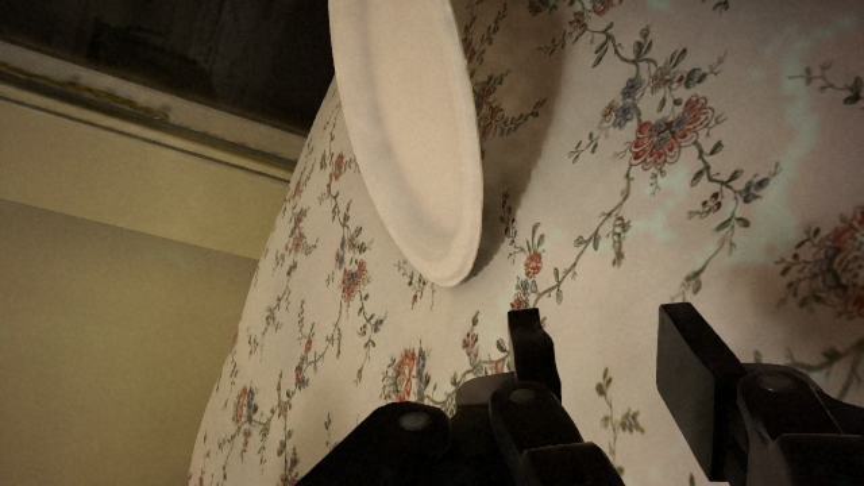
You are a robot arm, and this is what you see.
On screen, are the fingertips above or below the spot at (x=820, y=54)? Below.
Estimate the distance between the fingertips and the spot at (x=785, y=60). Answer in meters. Approximately 0.185 metres.
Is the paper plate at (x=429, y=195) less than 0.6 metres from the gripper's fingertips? Yep.
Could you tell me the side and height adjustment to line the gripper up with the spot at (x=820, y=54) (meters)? Right by 0.105 metres, then up by 0.059 metres.
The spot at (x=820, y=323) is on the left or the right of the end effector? Right.
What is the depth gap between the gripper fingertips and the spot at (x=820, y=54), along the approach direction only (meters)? Approximately 0.134 metres.
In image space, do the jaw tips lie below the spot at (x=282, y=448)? Nope.
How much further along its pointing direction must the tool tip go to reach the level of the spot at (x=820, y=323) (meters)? Approximately 0.063 metres.
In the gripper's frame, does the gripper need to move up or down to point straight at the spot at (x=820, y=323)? Down.
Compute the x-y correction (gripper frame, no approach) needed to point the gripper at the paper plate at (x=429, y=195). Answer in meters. Left by 0.046 metres, then down by 0.043 metres.
